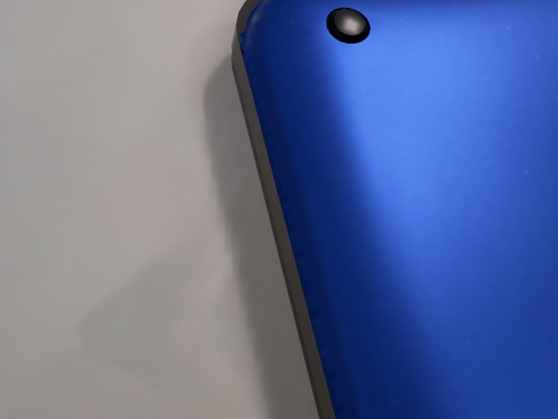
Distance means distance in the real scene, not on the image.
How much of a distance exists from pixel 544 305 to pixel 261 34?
80mm

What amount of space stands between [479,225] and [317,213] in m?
0.032

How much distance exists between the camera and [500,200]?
14.4 cm

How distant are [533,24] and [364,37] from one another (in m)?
0.041

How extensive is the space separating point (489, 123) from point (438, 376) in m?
0.055

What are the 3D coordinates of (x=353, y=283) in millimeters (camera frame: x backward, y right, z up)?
(-134, 14, -14)

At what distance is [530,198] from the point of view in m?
0.146

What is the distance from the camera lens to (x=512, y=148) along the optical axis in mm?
150

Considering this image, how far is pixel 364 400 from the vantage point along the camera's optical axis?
12.7 cm

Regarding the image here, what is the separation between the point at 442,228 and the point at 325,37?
47mm

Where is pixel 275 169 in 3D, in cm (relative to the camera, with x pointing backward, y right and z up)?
(-14.8, -0.1, 0.8)

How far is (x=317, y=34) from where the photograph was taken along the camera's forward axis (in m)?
0.153

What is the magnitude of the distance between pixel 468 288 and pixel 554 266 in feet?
0.063

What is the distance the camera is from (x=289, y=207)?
0.144 metres

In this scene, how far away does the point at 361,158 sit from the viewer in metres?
0.143

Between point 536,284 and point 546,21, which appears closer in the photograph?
point 536,284

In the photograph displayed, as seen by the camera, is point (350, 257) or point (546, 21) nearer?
point (350, 257)

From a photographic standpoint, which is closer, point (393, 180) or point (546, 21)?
point (393, 180)

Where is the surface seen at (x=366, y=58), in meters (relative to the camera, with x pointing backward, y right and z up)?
(-0.152, 0.018, 0.032)

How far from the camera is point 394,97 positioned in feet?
0.490

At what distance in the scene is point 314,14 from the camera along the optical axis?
15.5 centimetres
